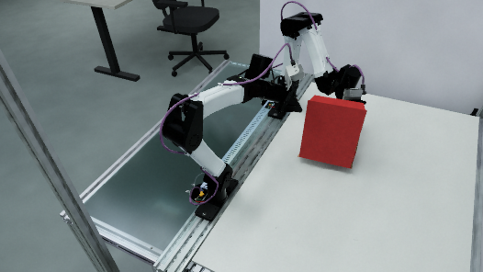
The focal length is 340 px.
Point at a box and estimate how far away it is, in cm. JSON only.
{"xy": [341, 137], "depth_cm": 115.0}
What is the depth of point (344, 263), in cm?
98.9
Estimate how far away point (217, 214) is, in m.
1.143
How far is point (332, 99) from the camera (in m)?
1.096
